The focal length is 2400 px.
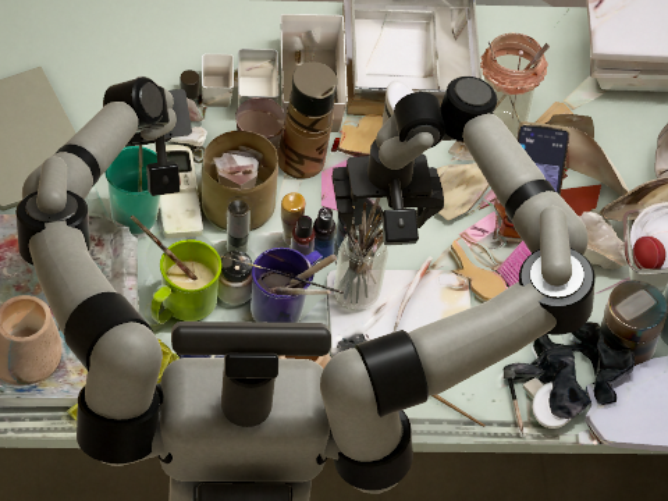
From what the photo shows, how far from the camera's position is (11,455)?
13.813 ft

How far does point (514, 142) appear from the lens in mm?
2896

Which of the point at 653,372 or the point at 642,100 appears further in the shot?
the point at 642,100

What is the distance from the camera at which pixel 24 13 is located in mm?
3755

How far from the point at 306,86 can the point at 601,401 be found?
0.618 meters

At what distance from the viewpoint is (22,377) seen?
334.7 centimetres

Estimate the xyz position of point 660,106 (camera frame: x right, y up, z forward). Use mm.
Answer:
(509, 225, 3748)

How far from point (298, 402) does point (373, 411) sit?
0.115 metres

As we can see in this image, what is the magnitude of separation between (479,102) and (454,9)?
892 mm

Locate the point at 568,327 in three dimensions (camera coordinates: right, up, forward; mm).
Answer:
(273, -90, 2794)

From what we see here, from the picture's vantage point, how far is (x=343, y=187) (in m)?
3.043

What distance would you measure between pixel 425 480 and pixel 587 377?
2.760ft

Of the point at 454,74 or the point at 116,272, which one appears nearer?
the point at 116,272

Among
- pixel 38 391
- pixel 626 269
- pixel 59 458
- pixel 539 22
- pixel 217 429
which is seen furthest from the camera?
pixel 59 458

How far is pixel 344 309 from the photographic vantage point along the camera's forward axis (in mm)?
3484

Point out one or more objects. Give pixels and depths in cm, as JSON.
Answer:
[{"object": "tall brown black cylinder", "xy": [304, 116], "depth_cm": 349.6}, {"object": "white sheet", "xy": [643, 404], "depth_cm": 342.3}, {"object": "beige speckled pot", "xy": [17, 322], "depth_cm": 338.3}]

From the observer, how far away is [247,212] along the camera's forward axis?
3.454 m

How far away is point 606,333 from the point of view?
3.448 meters
